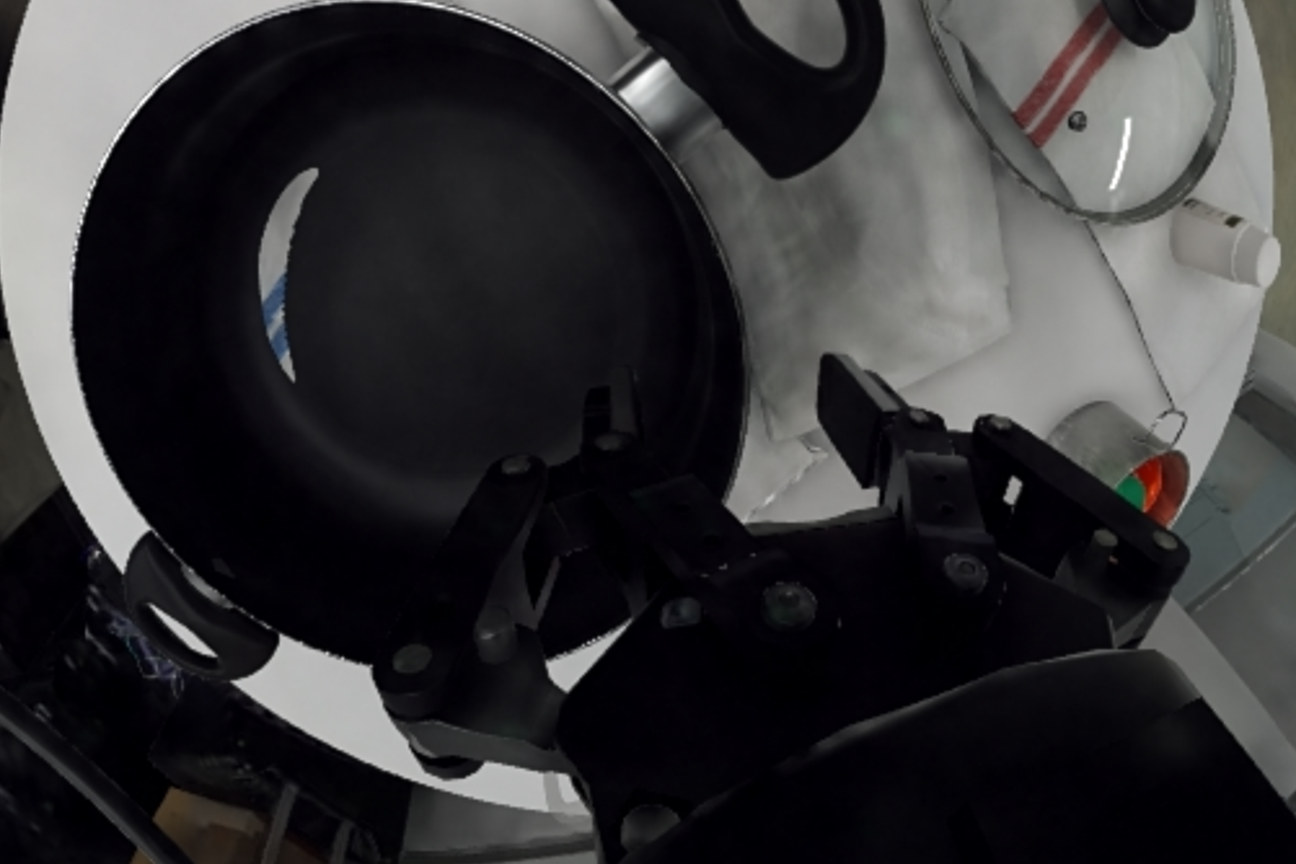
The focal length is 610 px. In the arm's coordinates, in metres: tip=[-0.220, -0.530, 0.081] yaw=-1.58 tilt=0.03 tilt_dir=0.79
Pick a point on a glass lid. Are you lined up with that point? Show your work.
Glass lid: pixel (1077, 81)
Spot straight below the gripper: (686, 297)
Offset right in the picture: about 0.182 m
Offset up in the picture: about 0.105 m
Picture right, in the arm's axes = (cos(yaw), sin(yaw)) = (cos(-1.58), sin(-1.58)) = (-0.009, -1.000)
Picture up, in the arm's axes = (-sin(yaw), cos(yaw)) = (1.000, -0.009)
Move = offset right * picture right + offset up * picture up = 0.182 * (-0.009, -1.000) + 0.105 * (1.000, -0.009) = (0.103, -0.183) m
Target = tip + move = (-0.220, -0.530) + (0.103, -0.183) = (-0.117, -0.713) m
Length of the move = sqrt(0.103^2 + (-0.183)^2) = 0.210 m
Lined up (within 0.02 m)? 0.210 >= 0.02, so no
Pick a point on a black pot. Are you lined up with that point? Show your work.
Black pot: pixel (544, 195)
Spot straight below the gripper: (686, 297)
Offset right in the picture: about -0.056 m
Offset up in the picture: about 0.044 m
Picture right, in the arm's axes = (cos(yaw), sin(yaw)) = (cos(-1.58), sin(-1.58)) = (-0.009, -1.000)
Picture up, in the arm's axes = (-sin(yaw), cos(yaw)) = (1.000, -0.009)
Move = offset right * picture right + offset up * picture up = -0.056 * (-0.009, -1.000) + 0.044 * (1.000, -0.009) = (0.045, 0.056) m
Target = tip + move = (-0.220, -0.530) + (0.045, 0.056) = (-0.175, -0.474) m
Length of the move = sqrt(0.045^2 + 0.056^2) = 0.072 m
Lined up (within 0.02 m)? 0.072 >= 0.02, so no
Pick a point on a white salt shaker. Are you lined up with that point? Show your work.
White salt shaker: pixel (1214, 239)
Spot straight below the gripper: (686, 297)
Offset right in the picture: about 0.302 m
Offset up in the picture: about 0.039 m
Picture right, in the arm's axes = (cos(yaw), sin(yaw)) = (cos(-1.58), sin(-1.58)) = (-0.009, -1.000)
Picture up, in the arm's axes = (-sin(yaw), cos(yaw)) = (1.000, -0.009)
Move = offset right * picture right + offset up * picture up = 0.302 * (-0.009, -1.000) + 0.039 * (1.000, -0.009) = (0.036, -0.302) m
Target = tip + move = (-0.220, -0.530) + (0.036, -0.302) = (-0.184, -0.832) m
Length of the move = sqrt(0.036^2 + (-0.302)^2) = 0.304 m
Lined up (within 0.02 m)? 0.304 >= 0.02, so no
